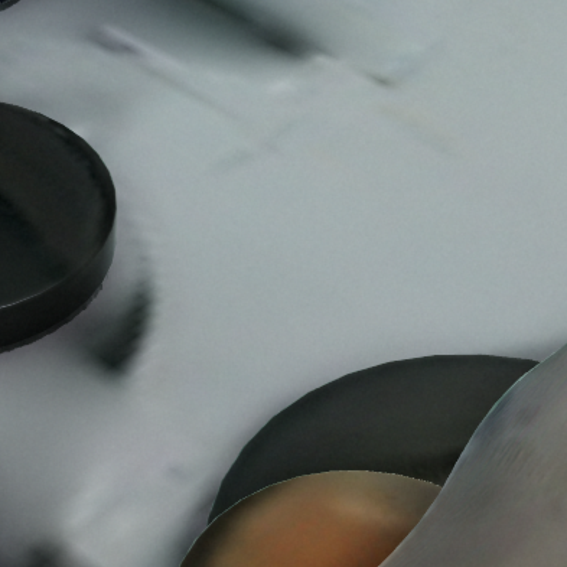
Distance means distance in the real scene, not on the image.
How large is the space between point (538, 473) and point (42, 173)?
0.10m

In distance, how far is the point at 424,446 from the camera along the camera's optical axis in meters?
0.23

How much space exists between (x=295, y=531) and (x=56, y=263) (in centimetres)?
6.0

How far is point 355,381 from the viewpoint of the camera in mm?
240

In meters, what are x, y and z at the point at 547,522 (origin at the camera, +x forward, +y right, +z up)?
(0.193, 0.030, -0.027)

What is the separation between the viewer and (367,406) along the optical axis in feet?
0.78

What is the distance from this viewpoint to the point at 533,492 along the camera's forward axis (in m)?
0.20

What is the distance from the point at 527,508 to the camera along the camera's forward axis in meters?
0.20

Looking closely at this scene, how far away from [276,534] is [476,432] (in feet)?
0.09

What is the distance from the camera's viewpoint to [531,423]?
0.684 ft

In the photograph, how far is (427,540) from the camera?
19.6 centimetres

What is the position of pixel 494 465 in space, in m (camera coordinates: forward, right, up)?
(0.205, 0.025, -0.022)

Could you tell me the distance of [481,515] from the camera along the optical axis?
196 millimetres
